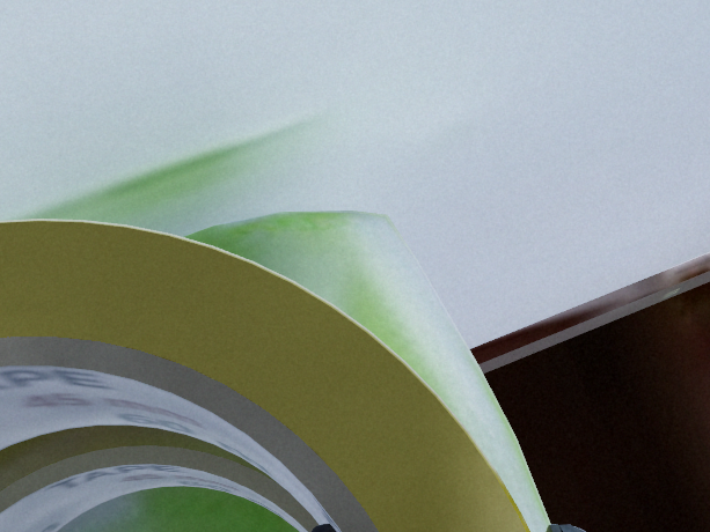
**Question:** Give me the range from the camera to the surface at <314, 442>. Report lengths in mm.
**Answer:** It's roughly 93 millimetres from the lens.

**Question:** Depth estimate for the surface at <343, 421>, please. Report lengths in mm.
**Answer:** Somewhere near 94 millimetres.

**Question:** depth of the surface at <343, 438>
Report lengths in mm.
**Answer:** About 93 millimetres.

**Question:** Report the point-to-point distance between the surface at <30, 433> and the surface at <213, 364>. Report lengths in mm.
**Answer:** About 49 millimetres, straight-line.

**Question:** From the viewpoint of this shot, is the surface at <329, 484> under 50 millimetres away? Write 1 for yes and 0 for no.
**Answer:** 0

